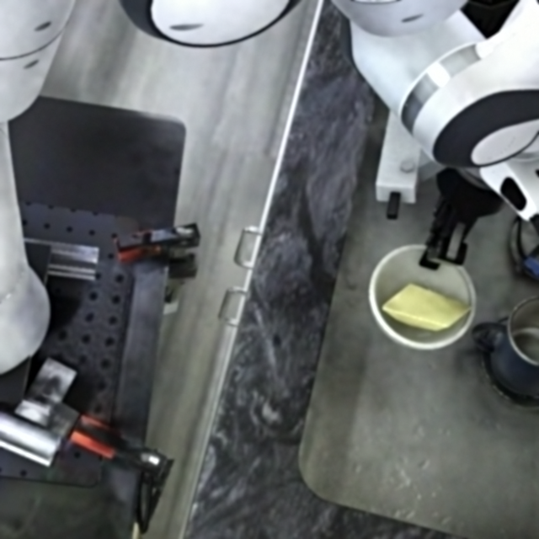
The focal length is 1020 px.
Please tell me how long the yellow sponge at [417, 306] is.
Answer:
I make the yellow sponge at [417, 306] about 6.8 cm.
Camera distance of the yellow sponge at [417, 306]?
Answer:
Somewhere near 106.5 cm.
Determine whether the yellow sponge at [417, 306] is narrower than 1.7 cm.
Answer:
No
